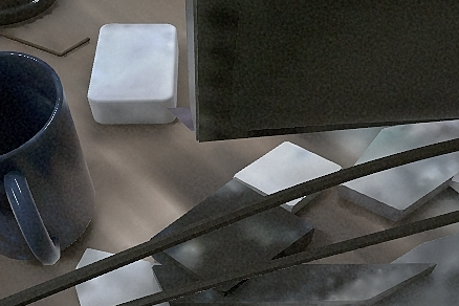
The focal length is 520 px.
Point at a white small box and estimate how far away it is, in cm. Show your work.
Location: (143, 56)
Edge pixels: (91, 74), (178, 74)
Span in the image = 178 - 91 = 87 px
Actual span: about 6.8 cm
Distance from the camera = focal length * actual span / span in the image = 520 * 6.8 / 87 = 40.6 cm
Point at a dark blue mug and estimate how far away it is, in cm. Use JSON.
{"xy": [1, 134], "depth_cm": 33.8}
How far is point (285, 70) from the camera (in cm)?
20.7
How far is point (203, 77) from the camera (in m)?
0.209
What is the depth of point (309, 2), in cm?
17.7
